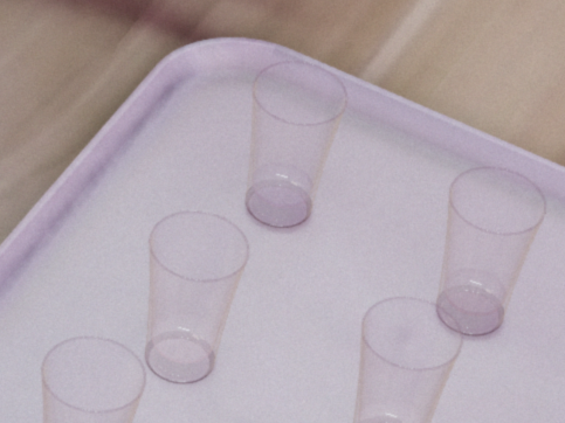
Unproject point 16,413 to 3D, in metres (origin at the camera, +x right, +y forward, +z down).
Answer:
(-0.088, 1.173, 0.067)

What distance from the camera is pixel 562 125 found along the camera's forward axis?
132.2cm

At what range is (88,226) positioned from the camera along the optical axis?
1243mm

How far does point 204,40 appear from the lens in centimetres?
130.5

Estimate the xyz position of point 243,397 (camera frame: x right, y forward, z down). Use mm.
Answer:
(-13, 1193, 63)

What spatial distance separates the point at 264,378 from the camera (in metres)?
1.201

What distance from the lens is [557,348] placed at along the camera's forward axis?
1.232 m

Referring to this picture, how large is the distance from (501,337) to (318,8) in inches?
7.14

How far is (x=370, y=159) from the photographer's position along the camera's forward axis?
1.290 m

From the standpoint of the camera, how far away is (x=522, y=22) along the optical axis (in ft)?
4.473

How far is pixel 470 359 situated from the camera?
122.2 cm

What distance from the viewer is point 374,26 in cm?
134.9

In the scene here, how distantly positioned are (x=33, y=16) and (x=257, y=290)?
0.529 feet

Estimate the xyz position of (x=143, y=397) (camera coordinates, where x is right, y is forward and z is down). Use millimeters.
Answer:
(-47, 1186, 62)
